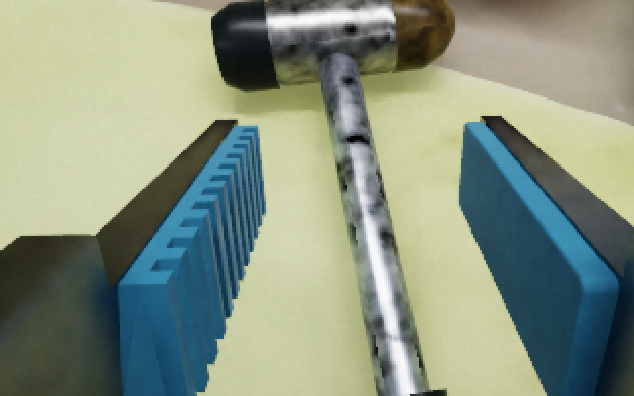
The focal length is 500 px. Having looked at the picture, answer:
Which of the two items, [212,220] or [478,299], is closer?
[212,220]

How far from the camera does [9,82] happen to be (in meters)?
0.154

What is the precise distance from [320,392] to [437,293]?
0.035 m

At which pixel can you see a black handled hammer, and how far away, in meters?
(340,25), 0.126 meters

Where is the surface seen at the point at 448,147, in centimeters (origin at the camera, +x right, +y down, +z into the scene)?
(3.6, -1.4, 13.4)

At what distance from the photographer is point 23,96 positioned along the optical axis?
152 millimetres

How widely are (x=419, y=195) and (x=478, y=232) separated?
0.176 ft

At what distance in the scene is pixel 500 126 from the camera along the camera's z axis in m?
0.078

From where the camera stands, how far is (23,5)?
0.549ft

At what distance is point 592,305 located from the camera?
0.040m

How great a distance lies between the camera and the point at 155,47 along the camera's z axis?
0.156m

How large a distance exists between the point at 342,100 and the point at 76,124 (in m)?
0.076

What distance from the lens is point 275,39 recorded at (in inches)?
4.97

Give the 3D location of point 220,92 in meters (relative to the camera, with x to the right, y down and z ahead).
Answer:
(-0.027, -0.030, 0.147)

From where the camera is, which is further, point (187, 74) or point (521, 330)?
point (187, 74)

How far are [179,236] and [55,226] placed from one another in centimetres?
9.7

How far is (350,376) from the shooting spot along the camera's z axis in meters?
0.111

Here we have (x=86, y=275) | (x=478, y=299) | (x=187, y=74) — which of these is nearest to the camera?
(x=86, y=275)
